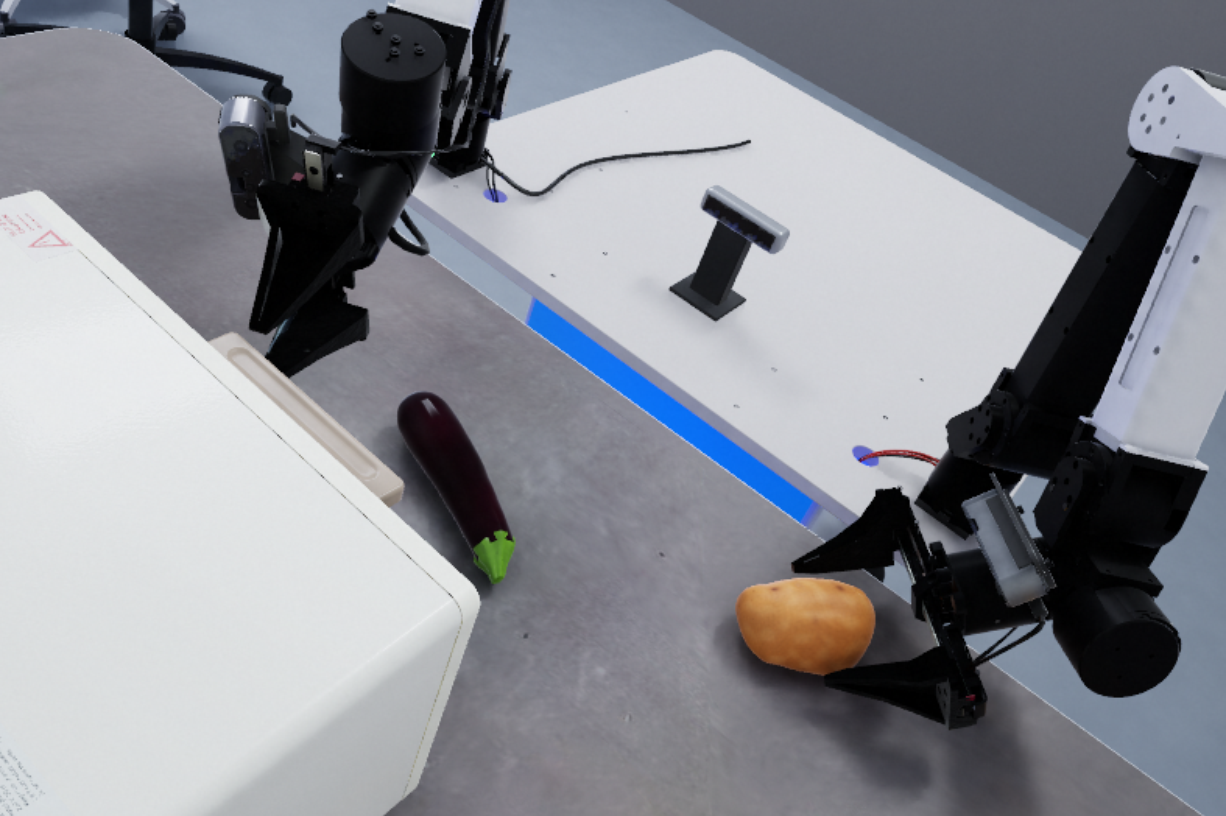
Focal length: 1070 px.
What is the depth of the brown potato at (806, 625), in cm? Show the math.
Actual size ≈ 9.4 cm
Opposite edges: (737, 620), (873, 631)
Size in the image = √((873 − 737)² + (631 − 620)²) = 136 px
Depth = focal length × actual size / size in the image = 1070 × 9.4 / 136 = 74.0 cm
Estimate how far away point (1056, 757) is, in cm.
76.4
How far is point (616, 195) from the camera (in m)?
1.183
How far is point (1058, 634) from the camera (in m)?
0.700
